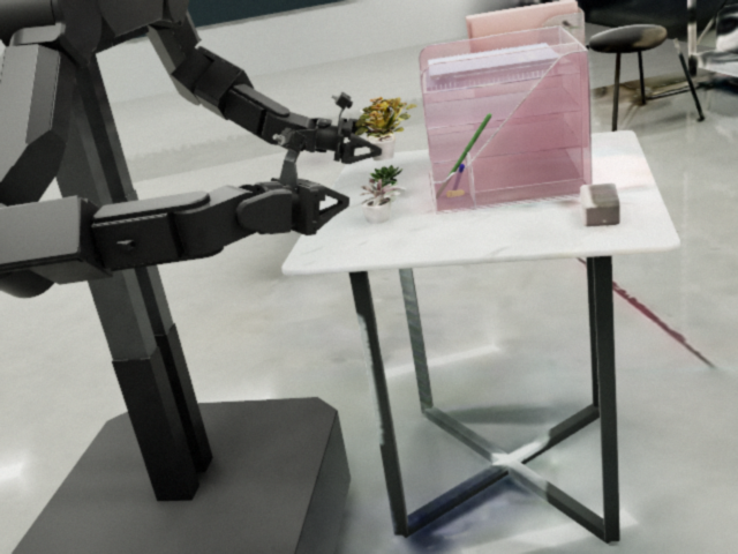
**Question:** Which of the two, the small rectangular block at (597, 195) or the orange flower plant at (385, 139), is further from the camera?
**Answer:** the orange flower plant

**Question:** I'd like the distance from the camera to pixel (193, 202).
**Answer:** 100 centimetres

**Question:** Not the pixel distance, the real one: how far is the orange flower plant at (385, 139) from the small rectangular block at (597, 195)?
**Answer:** 52 centimetres

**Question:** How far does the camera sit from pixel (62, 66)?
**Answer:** 112 centimetres

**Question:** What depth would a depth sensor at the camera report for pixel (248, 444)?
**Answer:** 186 centimetres

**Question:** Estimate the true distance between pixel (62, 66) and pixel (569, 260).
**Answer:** 230 centimetres

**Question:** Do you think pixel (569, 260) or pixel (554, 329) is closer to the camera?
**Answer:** pixel (554, 329)

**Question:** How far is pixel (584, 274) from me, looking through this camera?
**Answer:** 295 centimetres

